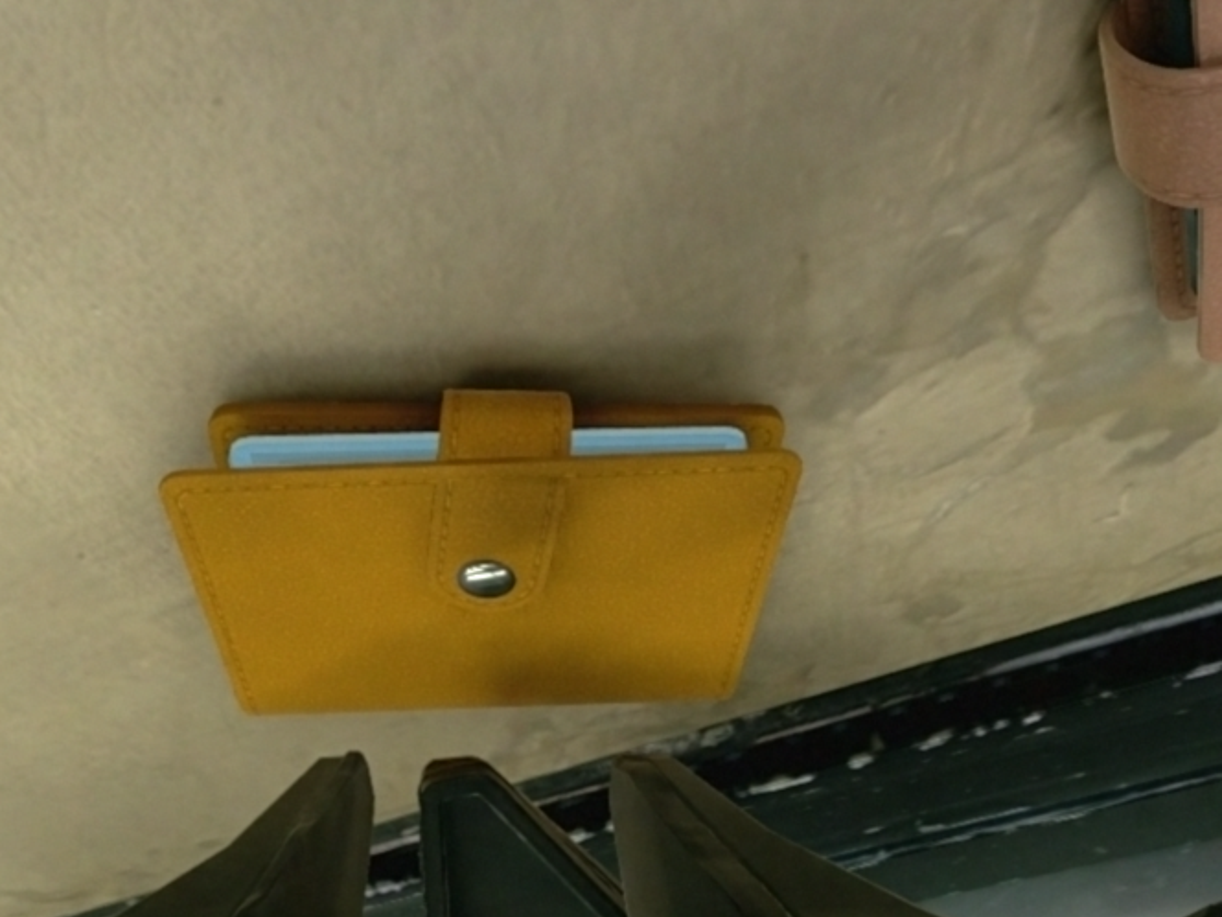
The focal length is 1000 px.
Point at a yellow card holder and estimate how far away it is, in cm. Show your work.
Location: (578, 529)
Edges: (184, 559), (781, 538)
Apparent size = √((781 - 184)² + (559 - 538)²) = 597 px
Physical size ≈ 10.4 cm
Distance = focal length · physical size / apparent size = 1000 · 10.4 / 597 = 17.4 cm
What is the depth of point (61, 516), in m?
0.20
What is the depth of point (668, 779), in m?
0.13
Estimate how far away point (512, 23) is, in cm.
13.2
